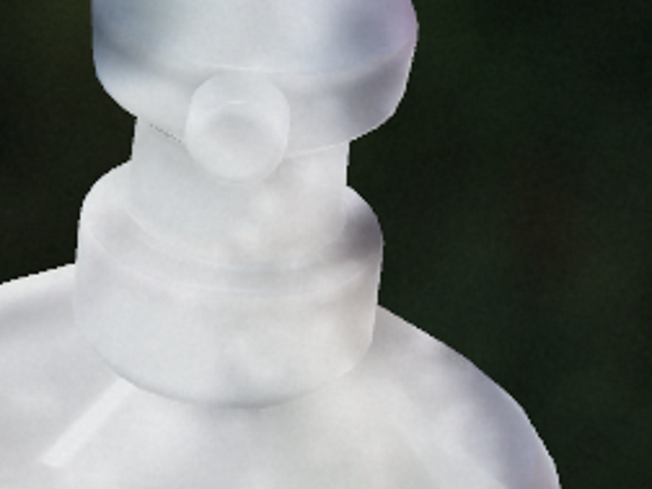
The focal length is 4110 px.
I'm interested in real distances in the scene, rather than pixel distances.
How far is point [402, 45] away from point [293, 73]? 15 mm
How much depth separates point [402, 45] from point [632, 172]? 207 mm
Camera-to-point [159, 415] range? 464 mm
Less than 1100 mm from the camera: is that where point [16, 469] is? Yep
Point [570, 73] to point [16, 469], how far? 197 mm
